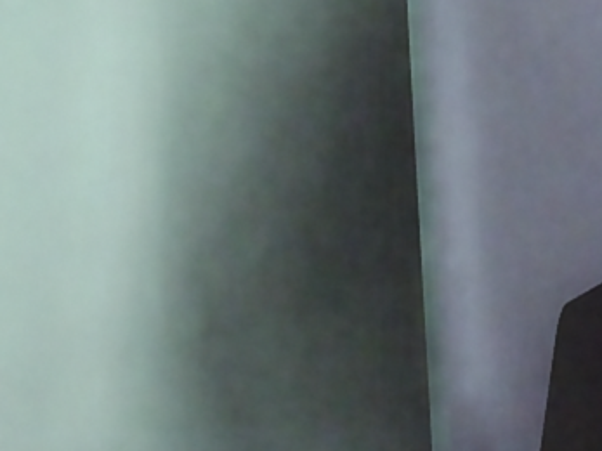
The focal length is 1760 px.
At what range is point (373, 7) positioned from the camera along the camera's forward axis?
0.612 ft

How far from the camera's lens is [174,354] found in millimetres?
172

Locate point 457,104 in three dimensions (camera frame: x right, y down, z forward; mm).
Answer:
(12, -10, 141)

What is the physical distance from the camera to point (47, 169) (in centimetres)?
18.0

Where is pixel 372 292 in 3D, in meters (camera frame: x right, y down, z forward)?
(0.007, 0.007, 0.174)

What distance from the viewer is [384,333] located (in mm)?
173

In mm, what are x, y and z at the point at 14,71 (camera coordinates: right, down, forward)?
(-30, -16, 185)

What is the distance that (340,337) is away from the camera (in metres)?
0.172

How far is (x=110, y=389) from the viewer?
171mm

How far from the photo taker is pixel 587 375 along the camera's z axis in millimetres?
76

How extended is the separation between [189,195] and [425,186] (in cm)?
4.3

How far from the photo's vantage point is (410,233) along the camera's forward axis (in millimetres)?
177

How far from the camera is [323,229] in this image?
0.177 m
